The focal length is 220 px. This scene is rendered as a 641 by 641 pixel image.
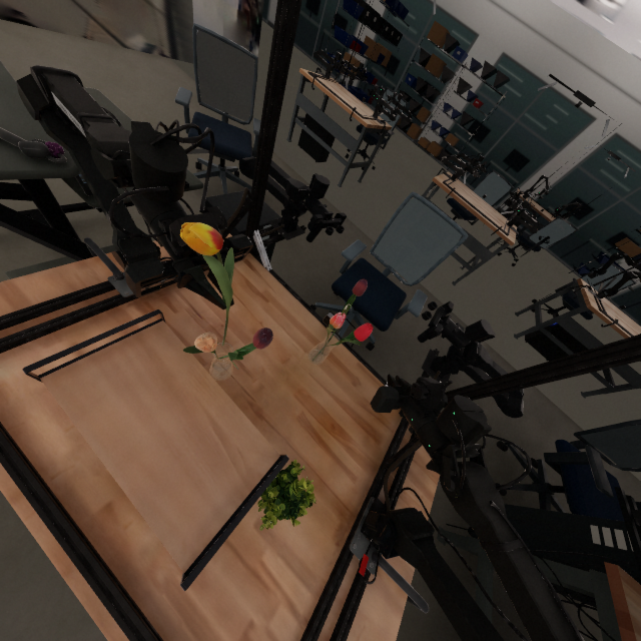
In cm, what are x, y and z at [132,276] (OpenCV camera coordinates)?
(-23.4, -5.4, 27.2)

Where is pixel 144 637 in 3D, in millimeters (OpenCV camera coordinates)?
(-279, 504, 346)

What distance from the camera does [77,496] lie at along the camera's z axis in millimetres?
403

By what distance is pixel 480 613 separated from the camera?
12.94 inches

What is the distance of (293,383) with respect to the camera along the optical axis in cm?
66.9

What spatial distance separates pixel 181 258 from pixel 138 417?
29.1 centimetres

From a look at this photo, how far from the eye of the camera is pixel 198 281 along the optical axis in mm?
329

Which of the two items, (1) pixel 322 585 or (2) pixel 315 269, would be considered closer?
(1) pixel 322 585

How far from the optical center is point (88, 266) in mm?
612

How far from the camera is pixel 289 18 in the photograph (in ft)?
1.337

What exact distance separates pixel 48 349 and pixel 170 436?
39.2cm

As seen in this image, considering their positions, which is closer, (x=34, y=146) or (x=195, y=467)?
(x=195, y=467)

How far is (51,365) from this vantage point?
48.0cm

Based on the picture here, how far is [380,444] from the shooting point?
0.676 m

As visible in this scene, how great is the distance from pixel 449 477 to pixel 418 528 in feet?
0.568

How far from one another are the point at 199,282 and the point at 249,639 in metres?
0.643

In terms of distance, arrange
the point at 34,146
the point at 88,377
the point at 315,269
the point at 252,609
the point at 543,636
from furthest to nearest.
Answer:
the point at 315,269, the point at 34,146, the point at 252,609, the point at 88,377, the point at 543,636

